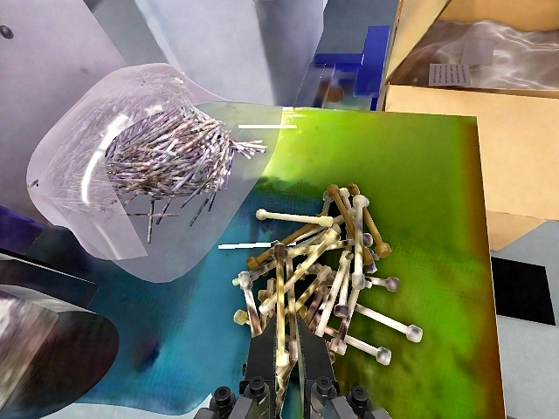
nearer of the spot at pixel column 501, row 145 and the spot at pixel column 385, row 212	spot at pixel column 385, row 212
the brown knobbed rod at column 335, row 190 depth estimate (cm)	23.8
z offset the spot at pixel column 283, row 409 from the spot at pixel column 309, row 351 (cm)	6.2
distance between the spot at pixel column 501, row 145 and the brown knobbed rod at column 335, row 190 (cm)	36.7
